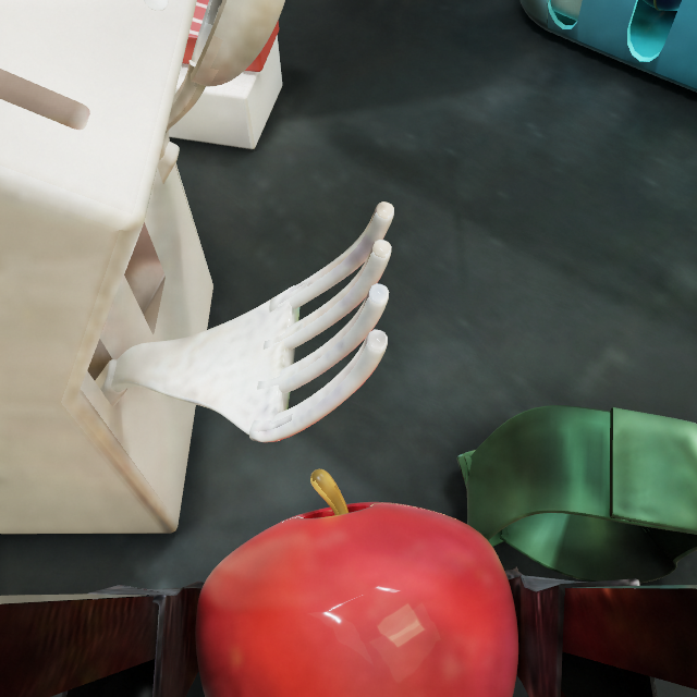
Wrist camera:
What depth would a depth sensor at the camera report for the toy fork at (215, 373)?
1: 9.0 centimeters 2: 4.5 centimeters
1
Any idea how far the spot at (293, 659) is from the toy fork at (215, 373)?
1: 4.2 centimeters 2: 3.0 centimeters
1
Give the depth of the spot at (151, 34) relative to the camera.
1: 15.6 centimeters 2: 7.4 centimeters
2
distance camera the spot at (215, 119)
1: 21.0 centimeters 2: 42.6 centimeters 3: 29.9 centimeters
1
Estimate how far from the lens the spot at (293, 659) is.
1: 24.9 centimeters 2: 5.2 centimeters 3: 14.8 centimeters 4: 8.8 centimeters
4
